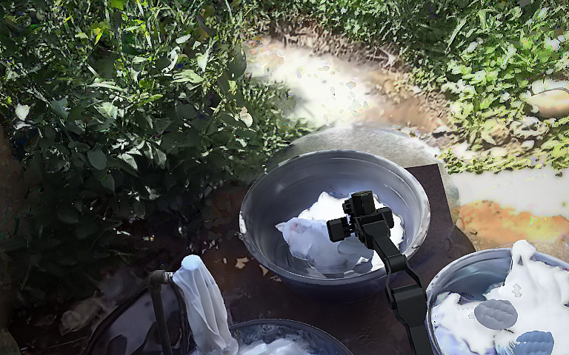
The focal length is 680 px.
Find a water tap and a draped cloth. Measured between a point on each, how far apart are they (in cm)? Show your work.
Water tap: at (152, 278), depth ~ 143.4 cm
Draped cloth: at (213, 316), depth ~ 150.0 cm
Offset in the image plane ~ 15.5 cm
Depth offset = 150.0 - 143.4 = 6.6 cm
Distance = sqrt(offset in the image plane**2 + depth offset**2) = sqrt(15.5**2 + 6.6**2) = 16.8 cm
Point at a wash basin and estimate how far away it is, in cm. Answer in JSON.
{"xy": [273, 330], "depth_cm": 174.0}
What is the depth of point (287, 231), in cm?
209.0
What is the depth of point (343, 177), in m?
2.232
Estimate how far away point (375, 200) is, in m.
2.188
